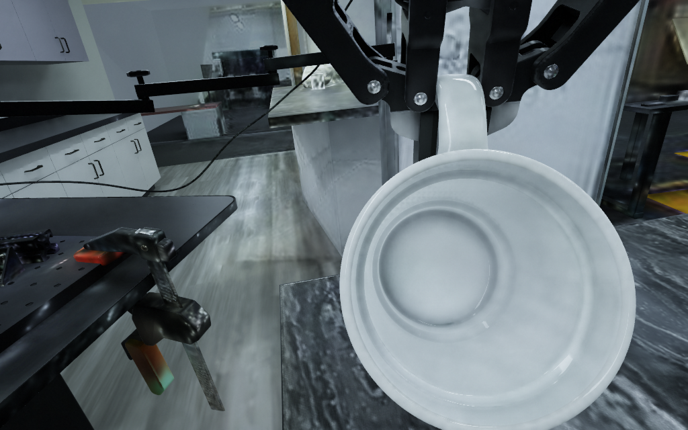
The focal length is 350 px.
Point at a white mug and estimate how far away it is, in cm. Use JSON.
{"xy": [517, 311], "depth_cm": 16.3}
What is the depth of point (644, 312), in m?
0.247
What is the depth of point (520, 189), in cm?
12.1
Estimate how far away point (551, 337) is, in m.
0.128
